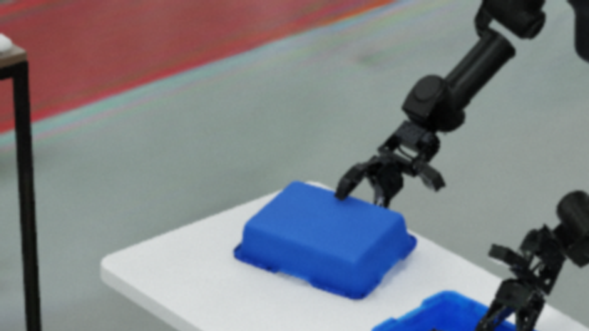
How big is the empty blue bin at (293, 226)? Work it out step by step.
Real size: about 30.7 cm
Edge pixels: (254, 214), (396, 263)
Size in the image = sqrt((396 - 254)^2 + (263 - 214)^2) = 150 px
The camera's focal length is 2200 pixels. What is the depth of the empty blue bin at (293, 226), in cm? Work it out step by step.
Depth = focal length * real size / size in the image = 2200 * 30.7 / 150 = 450.3 cm
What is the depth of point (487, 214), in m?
6.374
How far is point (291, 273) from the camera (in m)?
4.434
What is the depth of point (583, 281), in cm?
607.9
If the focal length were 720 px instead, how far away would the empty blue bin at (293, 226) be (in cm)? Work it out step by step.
Depth = focal length * real size / size in the image = 720 * 30.7 / 150 = 147.4 cm
